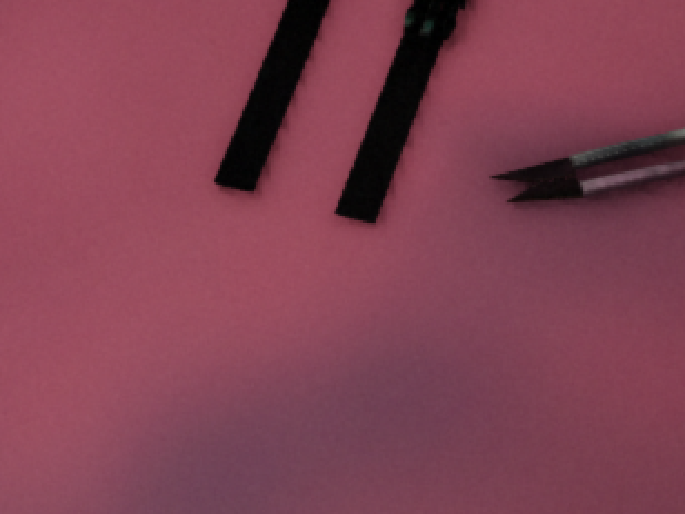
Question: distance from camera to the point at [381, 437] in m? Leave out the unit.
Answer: 1.30

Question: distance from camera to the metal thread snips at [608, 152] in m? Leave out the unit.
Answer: 1.36

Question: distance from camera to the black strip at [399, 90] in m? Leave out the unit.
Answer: 1.38

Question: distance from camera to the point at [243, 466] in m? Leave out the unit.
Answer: 1.29

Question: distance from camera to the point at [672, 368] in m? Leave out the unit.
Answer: 1.31

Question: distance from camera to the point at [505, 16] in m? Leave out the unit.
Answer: 1.41

